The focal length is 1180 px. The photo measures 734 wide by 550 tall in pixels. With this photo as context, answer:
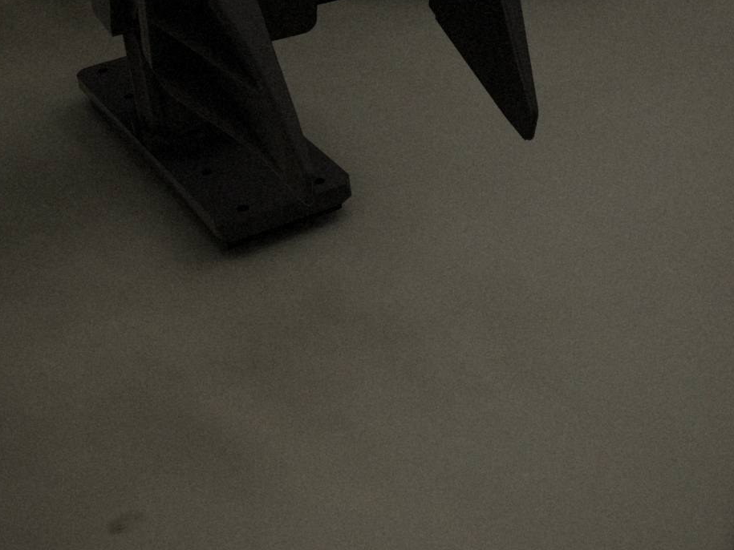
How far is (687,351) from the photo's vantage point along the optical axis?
0.472 m

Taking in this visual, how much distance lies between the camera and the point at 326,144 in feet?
2.058

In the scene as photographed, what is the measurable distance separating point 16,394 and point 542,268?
0.230m

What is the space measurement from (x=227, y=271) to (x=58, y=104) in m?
0.210

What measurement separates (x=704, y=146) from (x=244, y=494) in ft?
1.037

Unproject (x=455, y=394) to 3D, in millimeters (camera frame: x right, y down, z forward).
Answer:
(34, 47, 460)

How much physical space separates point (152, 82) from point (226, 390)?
180 millimetres

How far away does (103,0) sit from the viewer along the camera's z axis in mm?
544

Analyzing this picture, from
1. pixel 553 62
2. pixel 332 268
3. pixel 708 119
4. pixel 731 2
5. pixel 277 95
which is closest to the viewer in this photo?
pixel 277 95

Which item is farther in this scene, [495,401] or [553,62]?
[553,62]

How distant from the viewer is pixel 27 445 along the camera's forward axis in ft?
1.480

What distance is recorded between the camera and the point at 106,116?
0.658 metres

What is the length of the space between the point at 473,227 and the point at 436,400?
122 millimetres

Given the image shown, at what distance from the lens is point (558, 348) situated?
479 mm

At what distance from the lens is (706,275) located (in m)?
0.513

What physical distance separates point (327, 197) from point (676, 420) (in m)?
0.198

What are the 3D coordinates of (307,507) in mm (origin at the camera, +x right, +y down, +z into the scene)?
(-21, 82, 416)

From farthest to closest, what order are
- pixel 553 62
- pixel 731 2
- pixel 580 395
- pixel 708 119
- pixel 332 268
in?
pixel 731 2
pixel 553 62
pixel 708 119
pixel 332 268
pixel 580 395

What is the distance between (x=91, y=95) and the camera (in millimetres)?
656

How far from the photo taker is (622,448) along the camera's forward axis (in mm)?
430

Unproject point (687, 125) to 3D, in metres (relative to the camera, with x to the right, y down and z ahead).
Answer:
(0.169, -0.079, 0.621)

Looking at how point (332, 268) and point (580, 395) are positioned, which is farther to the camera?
point (332, 268)

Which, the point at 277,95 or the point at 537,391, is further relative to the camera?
the point at 537,391
